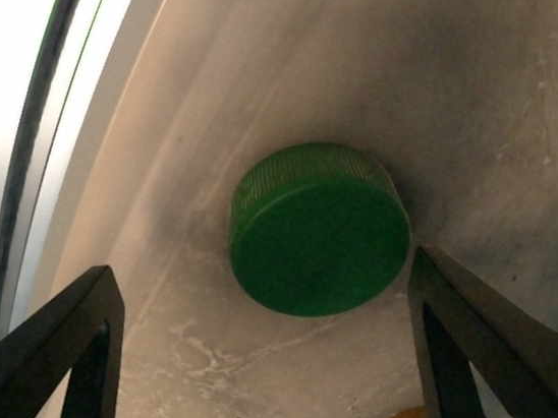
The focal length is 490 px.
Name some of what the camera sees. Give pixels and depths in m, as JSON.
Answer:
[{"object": "green bottle cap", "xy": [297, 225], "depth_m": 0.096}]

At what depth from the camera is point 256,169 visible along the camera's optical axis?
0.337 ft

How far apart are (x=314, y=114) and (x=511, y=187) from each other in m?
0.054

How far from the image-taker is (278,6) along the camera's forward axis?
3.33 inches

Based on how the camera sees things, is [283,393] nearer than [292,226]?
No

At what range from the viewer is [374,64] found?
0.092 m

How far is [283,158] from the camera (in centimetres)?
9.9

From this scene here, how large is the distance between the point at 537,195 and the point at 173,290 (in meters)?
0.100

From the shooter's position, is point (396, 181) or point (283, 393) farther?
point (283, 393)

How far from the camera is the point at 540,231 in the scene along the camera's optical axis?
12.0cm

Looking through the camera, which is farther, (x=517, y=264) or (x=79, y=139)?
(x=517, y=264)

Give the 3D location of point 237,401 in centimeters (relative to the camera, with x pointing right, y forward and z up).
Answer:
(-1.5, 16.8, -7.0)

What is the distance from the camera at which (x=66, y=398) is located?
0.085 meters

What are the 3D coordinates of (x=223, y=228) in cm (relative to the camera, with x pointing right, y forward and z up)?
(-1.3, 11.7, -0.5)

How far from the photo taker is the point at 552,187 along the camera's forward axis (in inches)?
4.39

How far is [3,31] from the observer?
8.7cm

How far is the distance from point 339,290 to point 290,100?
1.70 inches

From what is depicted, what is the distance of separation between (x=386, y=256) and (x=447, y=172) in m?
0.025
